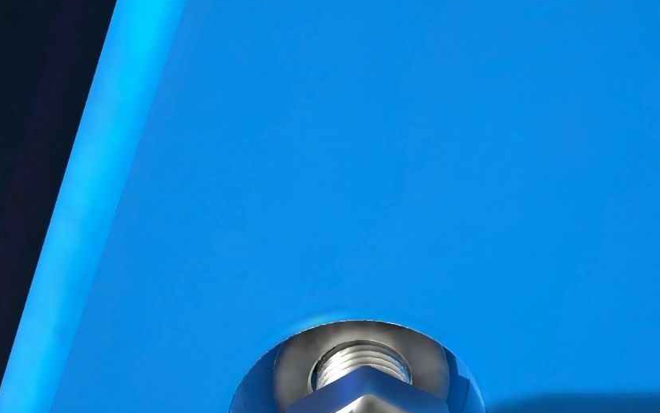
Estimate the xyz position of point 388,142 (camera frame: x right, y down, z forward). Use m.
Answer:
(0.008, -0.008, 0.102)

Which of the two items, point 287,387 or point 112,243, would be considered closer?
point 112,243

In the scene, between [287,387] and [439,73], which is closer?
[439,73]

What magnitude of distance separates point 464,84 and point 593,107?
1.7 cm

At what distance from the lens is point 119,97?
10.3cm

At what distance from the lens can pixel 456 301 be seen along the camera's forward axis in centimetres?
11.0

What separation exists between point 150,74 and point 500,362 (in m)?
0.064

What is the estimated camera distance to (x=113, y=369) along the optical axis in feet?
0.372

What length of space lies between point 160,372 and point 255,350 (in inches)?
0.57

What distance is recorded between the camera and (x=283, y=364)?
0.127m

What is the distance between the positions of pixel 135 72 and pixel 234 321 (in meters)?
0.037

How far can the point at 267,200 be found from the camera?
0.104 m

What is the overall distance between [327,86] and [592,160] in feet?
0.121

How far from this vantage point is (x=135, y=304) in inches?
4.32

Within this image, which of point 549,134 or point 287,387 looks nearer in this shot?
point 549,134

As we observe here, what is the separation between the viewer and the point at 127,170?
10.3 cm

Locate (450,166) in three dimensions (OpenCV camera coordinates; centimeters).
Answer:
(1.6, -0.5, 10.3)

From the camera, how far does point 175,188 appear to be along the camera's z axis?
0.104m

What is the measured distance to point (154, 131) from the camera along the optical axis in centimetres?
10.1

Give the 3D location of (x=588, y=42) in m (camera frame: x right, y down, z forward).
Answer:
(0.033, -0.021, 0.097)
